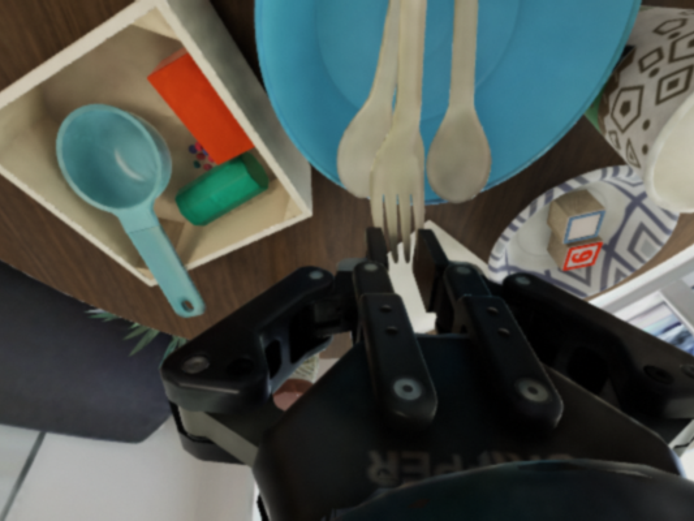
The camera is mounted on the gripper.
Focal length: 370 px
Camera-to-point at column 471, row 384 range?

8.4 cm

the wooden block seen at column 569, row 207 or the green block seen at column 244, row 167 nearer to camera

The green block

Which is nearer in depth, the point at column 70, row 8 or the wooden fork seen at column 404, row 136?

The wooden fork seen at column 404, row 136

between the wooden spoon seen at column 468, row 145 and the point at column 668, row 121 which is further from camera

The wooden spoon seen at column 468, row 145

